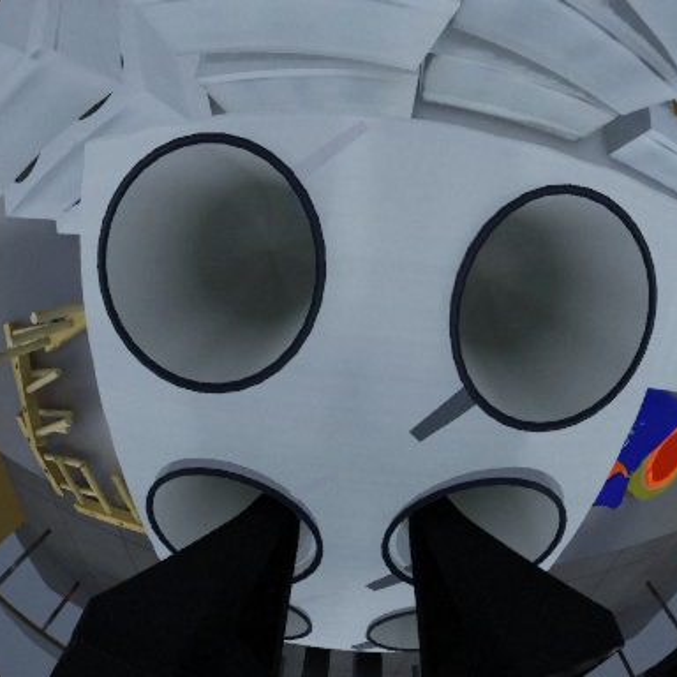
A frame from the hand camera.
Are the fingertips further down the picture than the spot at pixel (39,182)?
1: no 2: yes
2
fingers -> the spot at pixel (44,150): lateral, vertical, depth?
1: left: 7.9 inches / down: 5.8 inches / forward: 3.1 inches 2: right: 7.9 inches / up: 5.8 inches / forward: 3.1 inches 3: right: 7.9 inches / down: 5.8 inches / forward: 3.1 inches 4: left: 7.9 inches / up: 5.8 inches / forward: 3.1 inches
4
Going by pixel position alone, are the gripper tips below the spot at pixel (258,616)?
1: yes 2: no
2
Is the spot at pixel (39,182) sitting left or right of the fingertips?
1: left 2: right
1
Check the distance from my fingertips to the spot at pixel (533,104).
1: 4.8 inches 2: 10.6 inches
2
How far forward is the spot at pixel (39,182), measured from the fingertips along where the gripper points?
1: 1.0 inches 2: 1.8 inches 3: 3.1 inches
3
